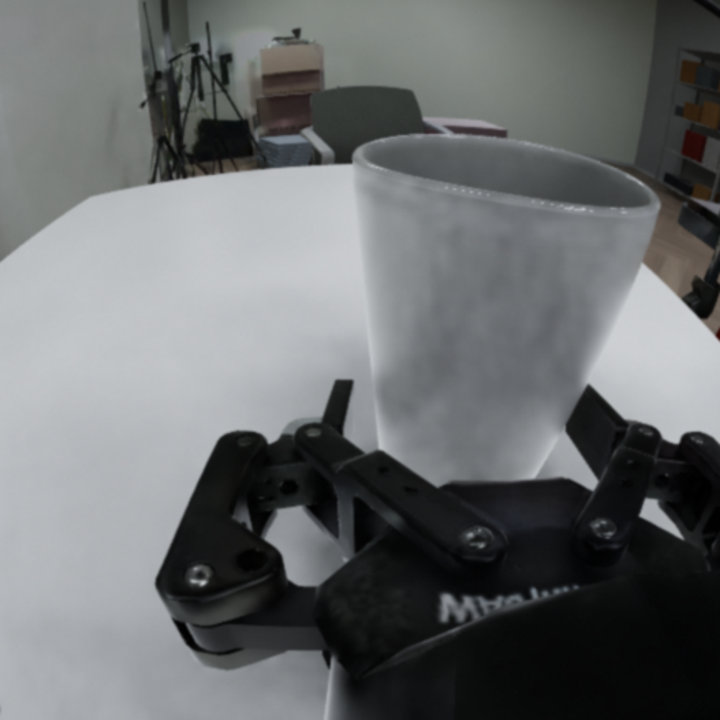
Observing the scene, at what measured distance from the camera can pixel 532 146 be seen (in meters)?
0.126

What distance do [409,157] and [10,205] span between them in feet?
4.735

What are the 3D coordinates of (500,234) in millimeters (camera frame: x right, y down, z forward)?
(26, -24, 73)

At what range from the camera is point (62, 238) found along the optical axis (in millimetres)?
462

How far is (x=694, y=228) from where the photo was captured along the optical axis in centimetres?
34.1

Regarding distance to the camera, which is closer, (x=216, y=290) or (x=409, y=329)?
(x=409, y=329)

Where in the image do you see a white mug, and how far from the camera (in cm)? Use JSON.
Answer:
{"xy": [478, 346], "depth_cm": 9.2}

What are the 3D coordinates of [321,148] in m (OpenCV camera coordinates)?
(-0.130, -0.703, 1.265)

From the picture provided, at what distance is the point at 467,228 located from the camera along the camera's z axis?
0.075 m

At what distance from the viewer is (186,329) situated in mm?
267

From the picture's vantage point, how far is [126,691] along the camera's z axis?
9.8 cm

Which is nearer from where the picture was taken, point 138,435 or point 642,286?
point 138,435

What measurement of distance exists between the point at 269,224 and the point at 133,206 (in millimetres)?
282

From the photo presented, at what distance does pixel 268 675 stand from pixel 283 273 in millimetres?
277

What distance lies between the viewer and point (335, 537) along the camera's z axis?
0.104 meters

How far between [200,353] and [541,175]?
0.690 ft

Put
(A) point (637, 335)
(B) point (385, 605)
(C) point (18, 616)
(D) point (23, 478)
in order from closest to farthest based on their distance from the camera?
(B) point (385, 605) → (C) point (18, 616) → (D) point (23, 478) → (A) point (637, 335)

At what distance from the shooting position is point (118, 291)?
1.047 ft
